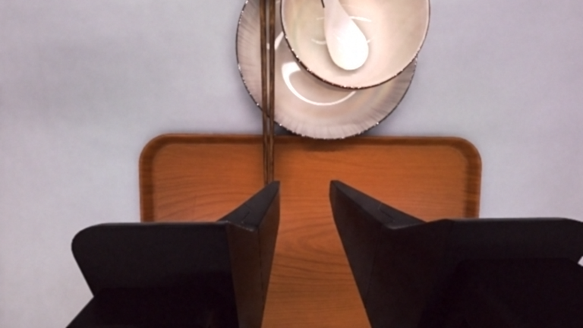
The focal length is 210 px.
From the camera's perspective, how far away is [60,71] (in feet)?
0.72

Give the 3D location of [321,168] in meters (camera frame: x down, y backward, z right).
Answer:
(0.005, -0.234, 0.034)

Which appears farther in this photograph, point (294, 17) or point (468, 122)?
point (468, 122)

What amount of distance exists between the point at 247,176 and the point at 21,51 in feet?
0.88

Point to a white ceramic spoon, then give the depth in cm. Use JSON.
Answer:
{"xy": [351, 50], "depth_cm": 21.3}

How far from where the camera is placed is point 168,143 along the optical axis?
225 millimetres

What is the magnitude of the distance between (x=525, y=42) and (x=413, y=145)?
17.9 cm

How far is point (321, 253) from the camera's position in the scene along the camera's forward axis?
0.24m

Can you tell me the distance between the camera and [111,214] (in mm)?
230

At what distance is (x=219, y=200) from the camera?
231 millimetres

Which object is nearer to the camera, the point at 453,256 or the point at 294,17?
the point at 453,256

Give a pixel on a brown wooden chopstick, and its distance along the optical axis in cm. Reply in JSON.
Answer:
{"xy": [263, 40], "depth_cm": 19.2}

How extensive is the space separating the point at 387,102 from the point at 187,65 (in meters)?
0.22

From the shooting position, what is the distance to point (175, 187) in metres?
0.23

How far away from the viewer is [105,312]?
0.122 feet

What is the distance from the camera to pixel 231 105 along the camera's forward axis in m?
0.23

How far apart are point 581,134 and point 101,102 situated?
1.825ft

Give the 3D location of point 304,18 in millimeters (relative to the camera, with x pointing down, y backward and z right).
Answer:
(-141, -200, 12)
